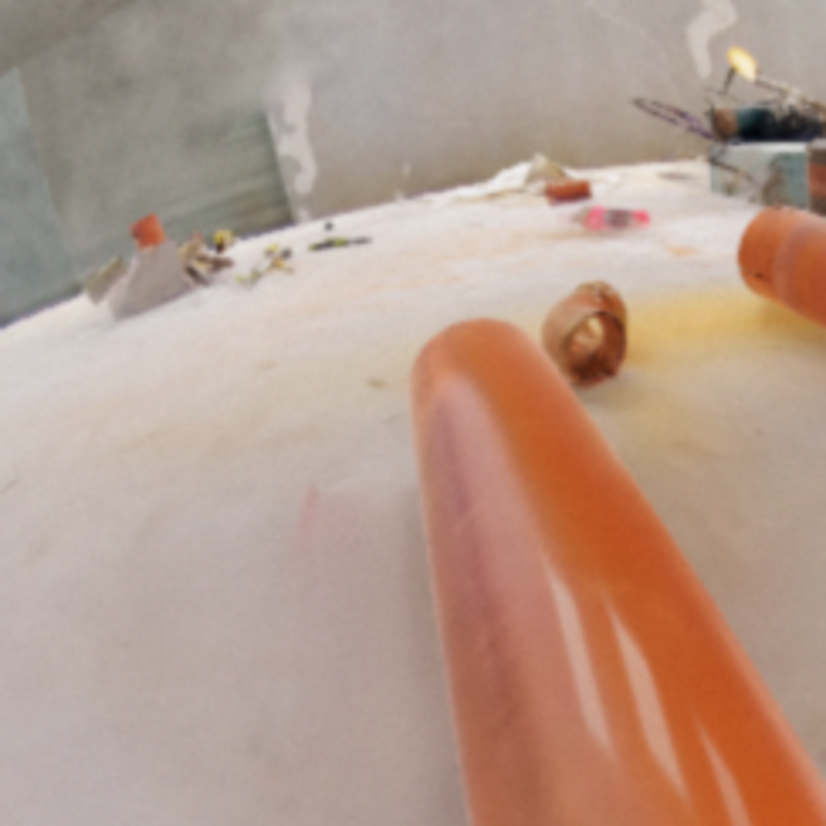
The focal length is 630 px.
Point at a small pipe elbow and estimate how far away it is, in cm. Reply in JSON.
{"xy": [590, 357], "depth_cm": 59.8}
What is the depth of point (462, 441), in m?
0.30
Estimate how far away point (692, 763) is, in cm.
13.6
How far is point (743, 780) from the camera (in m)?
0.13
